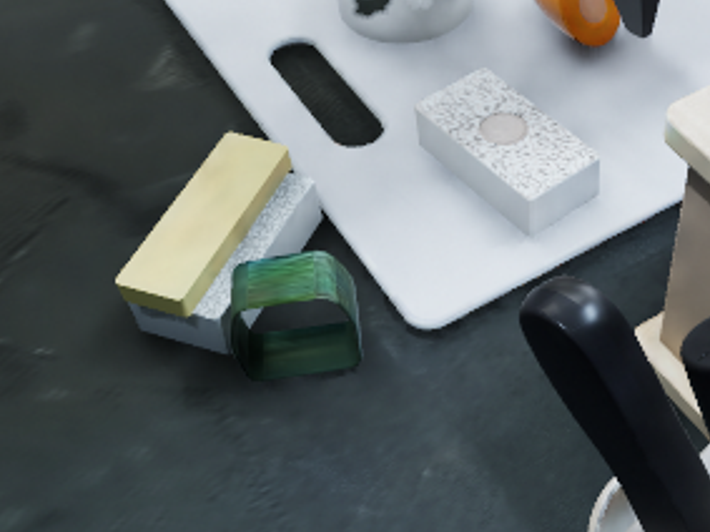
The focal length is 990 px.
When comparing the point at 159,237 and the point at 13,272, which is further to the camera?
the point at 13,272

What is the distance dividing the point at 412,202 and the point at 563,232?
0.199 ft

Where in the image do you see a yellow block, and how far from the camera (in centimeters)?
(217, 194), 36.7 centimeters

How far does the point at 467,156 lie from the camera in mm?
377

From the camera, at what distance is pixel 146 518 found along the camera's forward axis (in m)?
0.325

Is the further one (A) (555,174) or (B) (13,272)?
(B) (13,272)

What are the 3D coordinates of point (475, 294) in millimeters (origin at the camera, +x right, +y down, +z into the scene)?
(44, 10, 356)

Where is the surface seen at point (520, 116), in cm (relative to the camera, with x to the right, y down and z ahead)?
(6.5, -5.9, 38.3)

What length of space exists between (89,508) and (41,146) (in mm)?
176

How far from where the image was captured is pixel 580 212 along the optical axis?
0.375 metres

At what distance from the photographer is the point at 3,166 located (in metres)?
0.441

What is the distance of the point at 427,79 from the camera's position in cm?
43.9

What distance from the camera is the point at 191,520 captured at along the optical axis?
12.67 inches

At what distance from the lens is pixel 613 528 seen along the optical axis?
0.206m

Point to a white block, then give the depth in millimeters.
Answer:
(500, 161), 368 millimeters

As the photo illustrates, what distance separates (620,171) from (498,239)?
0.061m

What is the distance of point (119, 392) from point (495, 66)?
208 millimetres

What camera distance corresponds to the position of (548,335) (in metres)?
0.162
